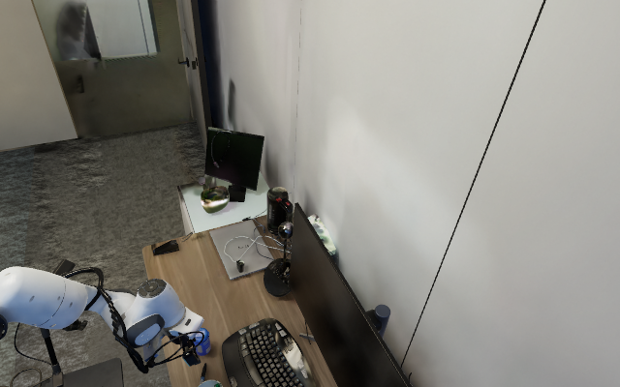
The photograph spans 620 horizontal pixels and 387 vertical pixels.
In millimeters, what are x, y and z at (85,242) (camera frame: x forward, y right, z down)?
(2819, -1528, 333)

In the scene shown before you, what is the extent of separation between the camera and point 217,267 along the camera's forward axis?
177.0cm

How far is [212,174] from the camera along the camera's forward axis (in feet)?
7.723

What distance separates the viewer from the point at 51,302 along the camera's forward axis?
845 millimetres

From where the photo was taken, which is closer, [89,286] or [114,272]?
[89,286]

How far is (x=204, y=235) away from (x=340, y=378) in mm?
943

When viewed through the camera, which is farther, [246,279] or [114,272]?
[114,272]

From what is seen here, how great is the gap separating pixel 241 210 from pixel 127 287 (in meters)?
0.901

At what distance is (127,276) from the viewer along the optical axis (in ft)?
8.597

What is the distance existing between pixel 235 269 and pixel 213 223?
23.30 inches

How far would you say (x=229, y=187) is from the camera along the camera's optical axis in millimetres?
2514

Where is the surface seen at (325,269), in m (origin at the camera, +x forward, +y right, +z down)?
(1.200, 0.046, 0.221)

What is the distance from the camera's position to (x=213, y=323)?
1.560 metres

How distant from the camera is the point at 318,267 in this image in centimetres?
125.7

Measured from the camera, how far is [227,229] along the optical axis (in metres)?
1.924

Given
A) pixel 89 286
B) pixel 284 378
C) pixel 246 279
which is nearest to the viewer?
pixel 89 286

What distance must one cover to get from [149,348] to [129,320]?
0.145m
